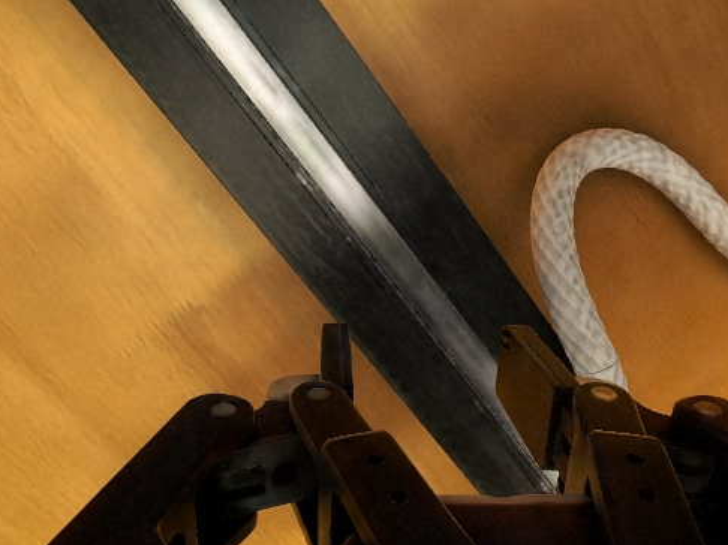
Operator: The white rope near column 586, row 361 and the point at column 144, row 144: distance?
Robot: roughly 20.9 cm
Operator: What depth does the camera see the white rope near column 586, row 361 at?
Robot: roughly 24.0 cm
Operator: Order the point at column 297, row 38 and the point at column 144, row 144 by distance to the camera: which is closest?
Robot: the point at column 297, row 38
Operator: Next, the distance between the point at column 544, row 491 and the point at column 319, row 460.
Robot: roughly 19.7 cm
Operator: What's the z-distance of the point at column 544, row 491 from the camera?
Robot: roughly 26.6 cm
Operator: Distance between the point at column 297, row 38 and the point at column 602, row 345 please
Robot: roughly 16.2 cm
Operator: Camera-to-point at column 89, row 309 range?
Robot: roughly 28.2 cm
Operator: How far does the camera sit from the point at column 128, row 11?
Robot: roughly 20.8 cm
